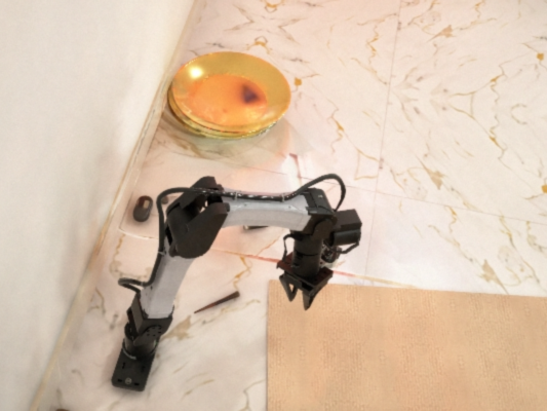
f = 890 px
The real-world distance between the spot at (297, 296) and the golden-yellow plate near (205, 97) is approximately 65 cm.
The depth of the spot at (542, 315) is 201 cm.
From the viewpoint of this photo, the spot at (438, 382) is 188 cm away.
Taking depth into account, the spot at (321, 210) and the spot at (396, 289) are 46 cm apart.
